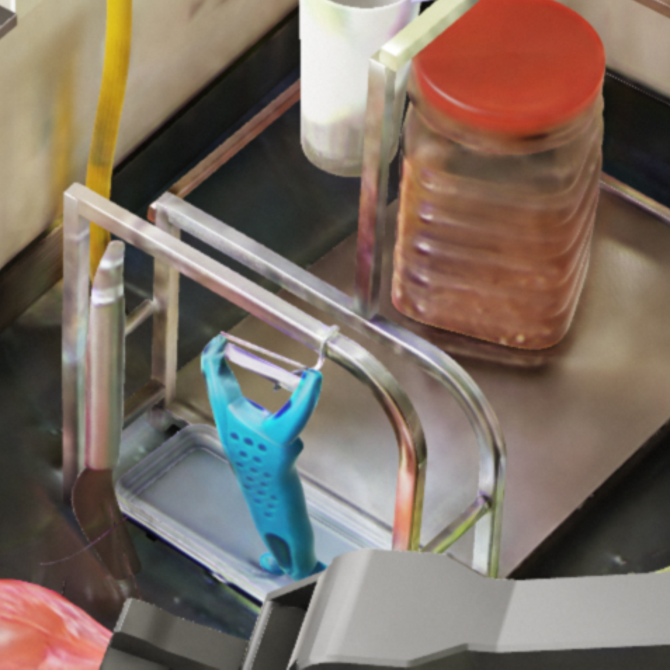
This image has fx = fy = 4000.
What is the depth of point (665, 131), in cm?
228.0
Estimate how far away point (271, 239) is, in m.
2.240
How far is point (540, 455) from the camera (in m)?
2.102
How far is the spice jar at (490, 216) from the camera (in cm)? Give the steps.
Physical span ≈ 10.8 cm
Edge pixels: (399, 211), (594, 223)
Span in pixels = √((594 - 399)² + (223 - 211)²) = 195 px
Depth = focal length × physical span / span in pixels = 4000 × 10.8 / 195 = 221.5 cm
